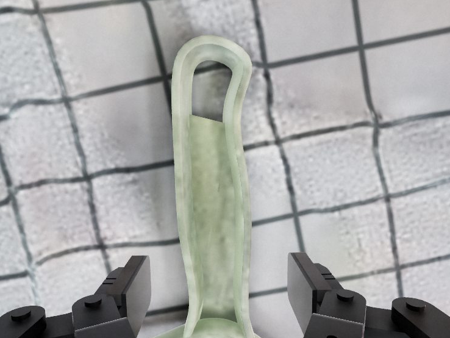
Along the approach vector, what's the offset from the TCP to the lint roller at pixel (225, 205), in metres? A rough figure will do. Something like 0.02 m.
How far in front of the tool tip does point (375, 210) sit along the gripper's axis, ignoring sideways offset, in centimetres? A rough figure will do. 3 cm more.
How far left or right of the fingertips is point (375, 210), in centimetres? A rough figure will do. 8 cm right, roughly.
